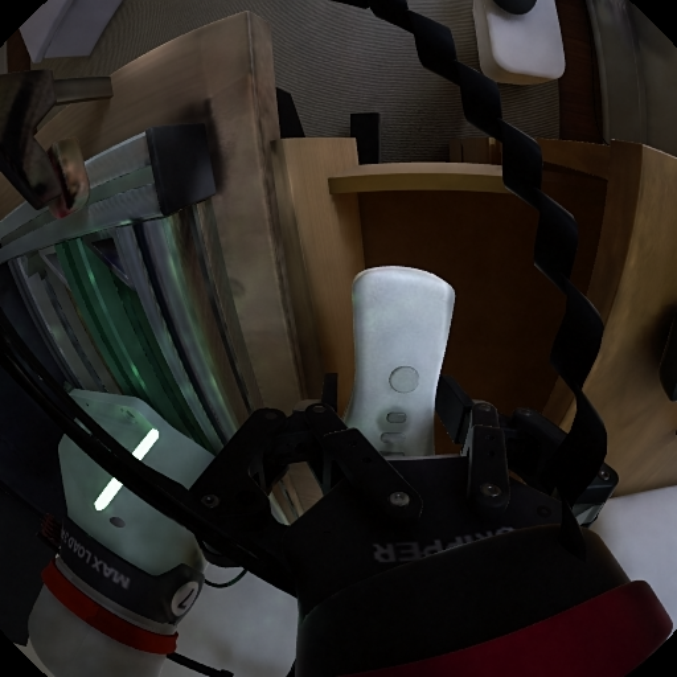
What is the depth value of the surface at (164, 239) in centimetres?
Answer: 11.4 cm, roughly.
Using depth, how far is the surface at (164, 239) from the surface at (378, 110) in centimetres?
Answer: About 76.3 cm.
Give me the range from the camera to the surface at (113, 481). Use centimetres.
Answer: Maybe 15.3 cm.
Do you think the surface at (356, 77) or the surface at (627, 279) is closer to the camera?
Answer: I'd say the surface at (627, 279).
